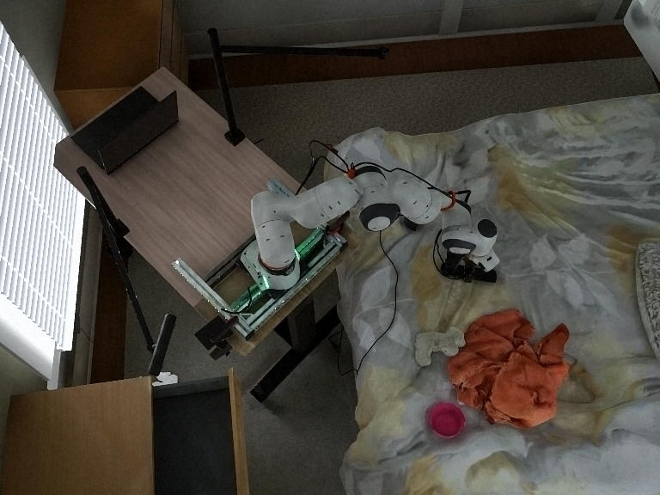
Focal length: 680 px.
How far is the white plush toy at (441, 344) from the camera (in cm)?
244.2
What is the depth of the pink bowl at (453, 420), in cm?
216.9
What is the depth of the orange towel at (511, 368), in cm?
223.1
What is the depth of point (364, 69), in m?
3.864
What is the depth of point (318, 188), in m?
2.019
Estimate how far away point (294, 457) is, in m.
2.948
